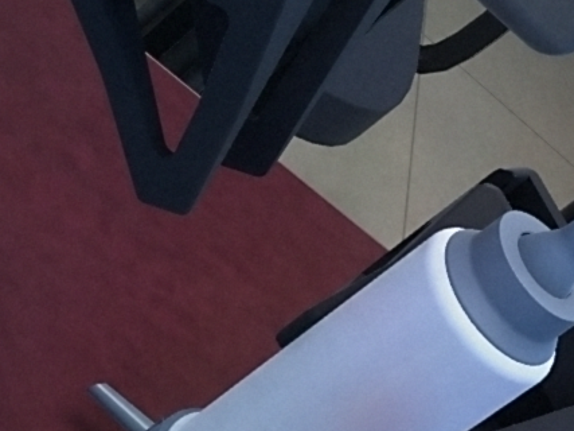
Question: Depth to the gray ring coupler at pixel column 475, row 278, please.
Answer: 45.6 centimeters

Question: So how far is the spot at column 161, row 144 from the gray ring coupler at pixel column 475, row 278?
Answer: 8.6 centimeters

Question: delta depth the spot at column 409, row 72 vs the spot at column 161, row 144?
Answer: 117.2 centimeters

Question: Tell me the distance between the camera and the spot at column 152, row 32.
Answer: 111.6 centimeters

